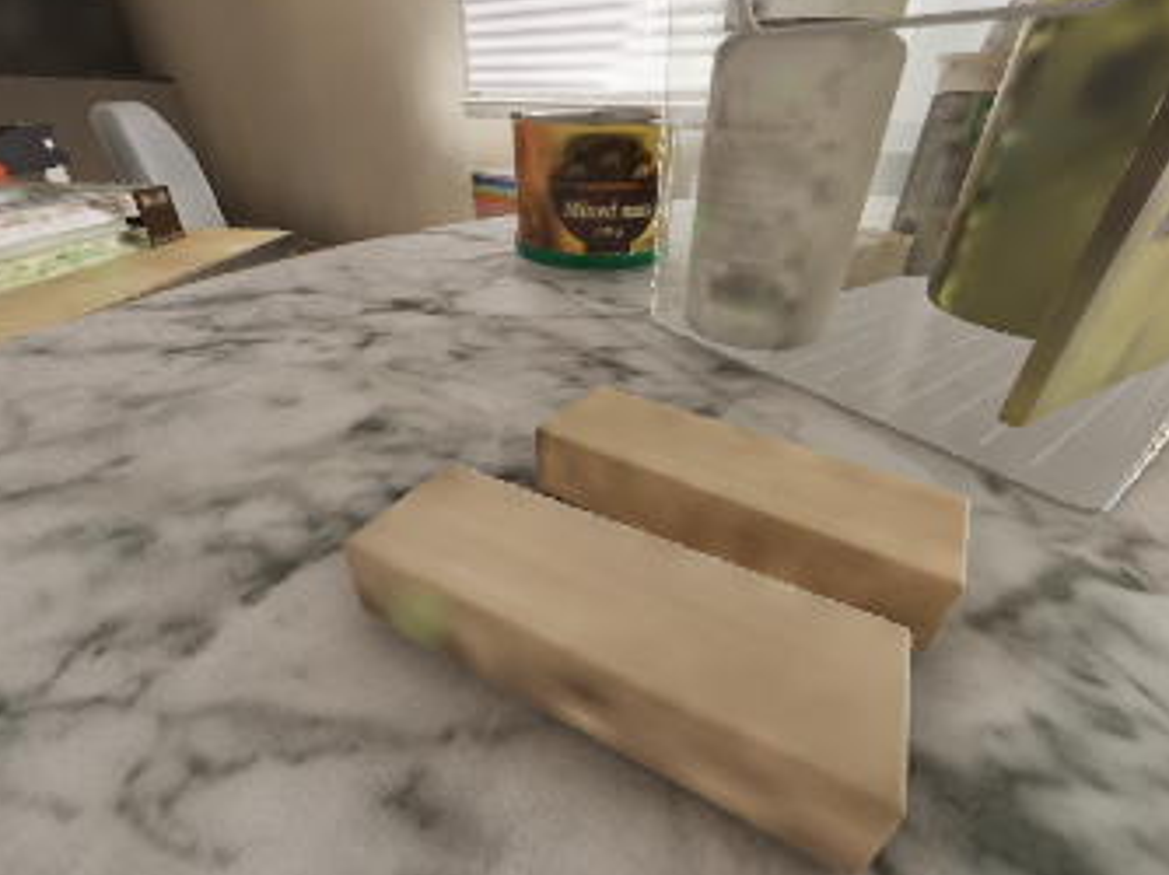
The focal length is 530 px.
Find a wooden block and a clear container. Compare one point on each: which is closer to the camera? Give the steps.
Wooden block: at (537, 614), depth ~ 6.7 cm
Clear container: at (953, 208), depth ~ 11.0 cm
Depths: 6.7 < 11.0
Closer to the camera: wooden block
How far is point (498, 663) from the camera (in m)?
0.07
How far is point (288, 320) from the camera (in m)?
0.20
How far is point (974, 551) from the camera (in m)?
0.10
